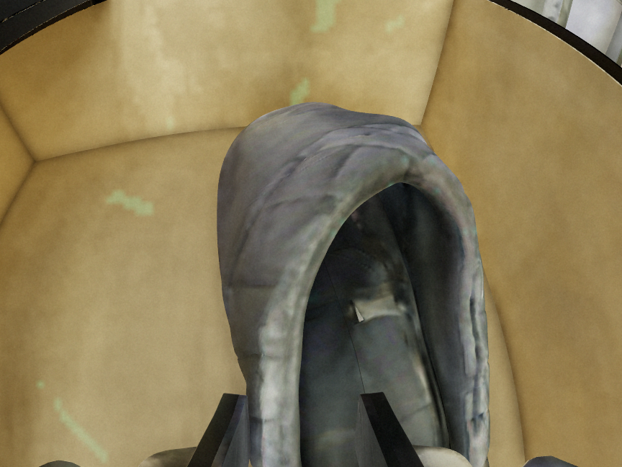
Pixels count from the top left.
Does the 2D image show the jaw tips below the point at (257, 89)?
Yes.
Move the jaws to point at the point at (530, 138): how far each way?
I'd say 11.4 cm to the right and 10.6 cm up.
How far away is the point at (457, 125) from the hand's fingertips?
That's about 20.6 cm.
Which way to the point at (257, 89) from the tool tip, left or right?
Easy: left.
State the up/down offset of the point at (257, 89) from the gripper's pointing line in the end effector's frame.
Target offset 17.3 cm up.
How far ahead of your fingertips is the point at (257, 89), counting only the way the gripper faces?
13.4 cm along the approach axis.
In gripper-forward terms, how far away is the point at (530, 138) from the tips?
Roughly 3.3 cm.
